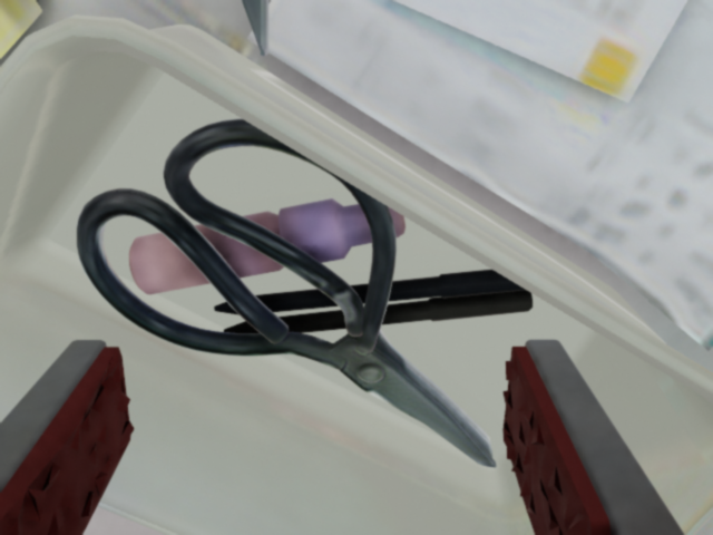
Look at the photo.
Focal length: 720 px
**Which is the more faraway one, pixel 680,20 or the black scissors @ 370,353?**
black scissors @ 370,353

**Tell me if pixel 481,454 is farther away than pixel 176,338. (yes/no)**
yes

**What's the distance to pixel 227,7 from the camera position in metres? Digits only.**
0.270

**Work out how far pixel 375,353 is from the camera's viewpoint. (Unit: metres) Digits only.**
0.314

